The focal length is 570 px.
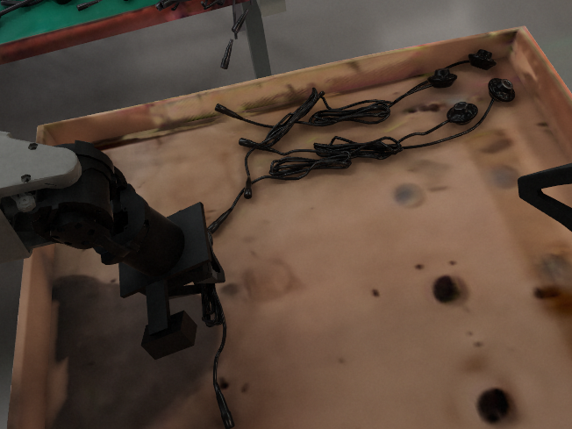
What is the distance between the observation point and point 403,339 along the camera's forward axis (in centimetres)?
62.5

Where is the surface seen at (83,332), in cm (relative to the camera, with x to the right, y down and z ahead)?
(-23.9, 13.9, 67.2)

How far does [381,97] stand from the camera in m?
0.825

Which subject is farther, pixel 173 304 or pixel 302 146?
pixel 302 146

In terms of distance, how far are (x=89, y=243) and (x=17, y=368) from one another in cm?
23.6

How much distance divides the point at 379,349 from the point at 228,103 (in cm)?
41.1

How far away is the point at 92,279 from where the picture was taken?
27.99 inches

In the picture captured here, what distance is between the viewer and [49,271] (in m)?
0.714

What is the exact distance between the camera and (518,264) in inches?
25.99

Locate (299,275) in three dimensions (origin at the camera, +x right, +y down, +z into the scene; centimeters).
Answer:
(1.6, 7.3, 68.2)

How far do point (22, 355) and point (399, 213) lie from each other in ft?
1.518

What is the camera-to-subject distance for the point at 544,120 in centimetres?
76.9

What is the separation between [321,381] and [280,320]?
0.083 metres

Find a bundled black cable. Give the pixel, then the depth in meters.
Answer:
[312,164], 0.752 meters

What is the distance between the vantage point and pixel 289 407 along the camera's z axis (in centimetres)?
59.8

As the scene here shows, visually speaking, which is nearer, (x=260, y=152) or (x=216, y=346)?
(x=216, y=346)

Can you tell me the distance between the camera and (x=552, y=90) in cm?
74.6

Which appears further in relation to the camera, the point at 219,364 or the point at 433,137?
the point at 433,137
